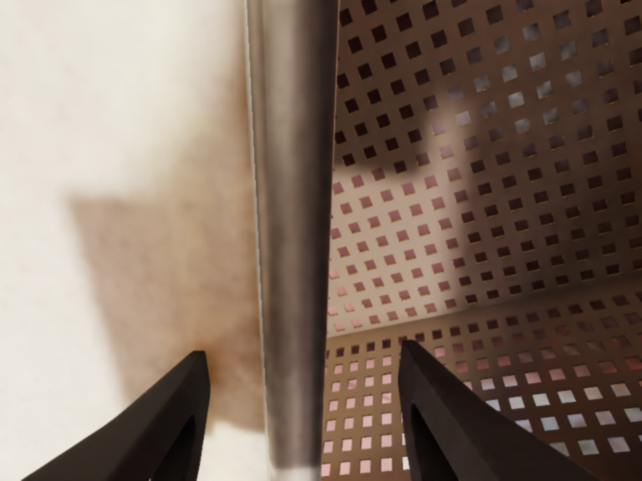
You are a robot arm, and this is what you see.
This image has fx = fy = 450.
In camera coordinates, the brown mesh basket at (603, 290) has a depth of 24.7 cm.
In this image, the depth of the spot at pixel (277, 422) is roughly 10.6 cm.
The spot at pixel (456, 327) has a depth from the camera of 28.9 cm.
